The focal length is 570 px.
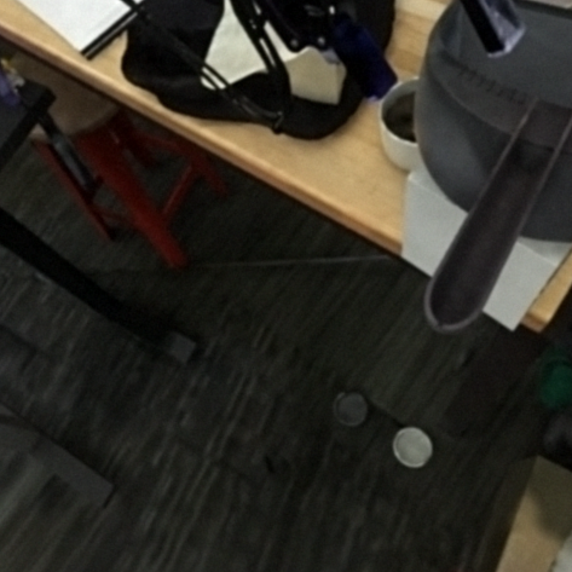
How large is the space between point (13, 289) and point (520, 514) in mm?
1505

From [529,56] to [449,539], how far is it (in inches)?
48.57

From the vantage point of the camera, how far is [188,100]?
0.64 m

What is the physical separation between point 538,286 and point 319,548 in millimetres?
1185

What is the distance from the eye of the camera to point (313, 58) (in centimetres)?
51.7

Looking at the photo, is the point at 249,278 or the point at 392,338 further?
the point at 249,278

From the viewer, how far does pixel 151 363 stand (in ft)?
5.39

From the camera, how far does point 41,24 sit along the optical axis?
2.507ft

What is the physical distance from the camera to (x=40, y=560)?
1.51 m

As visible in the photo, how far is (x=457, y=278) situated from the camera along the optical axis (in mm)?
291

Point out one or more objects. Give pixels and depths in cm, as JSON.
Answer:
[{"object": "grey dustpan", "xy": [500, 127], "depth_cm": 33.3}]

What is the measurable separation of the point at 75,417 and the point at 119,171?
0.75 meters

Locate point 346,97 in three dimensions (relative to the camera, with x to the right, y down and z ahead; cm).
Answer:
(6.5, -21.1, 61.8)

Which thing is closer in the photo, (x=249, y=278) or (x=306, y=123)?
(x=306, y=123)

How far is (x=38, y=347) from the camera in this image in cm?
170.5

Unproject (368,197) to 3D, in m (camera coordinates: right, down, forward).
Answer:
(0.083, -0.095, 0.596)

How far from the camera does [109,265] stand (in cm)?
176.4
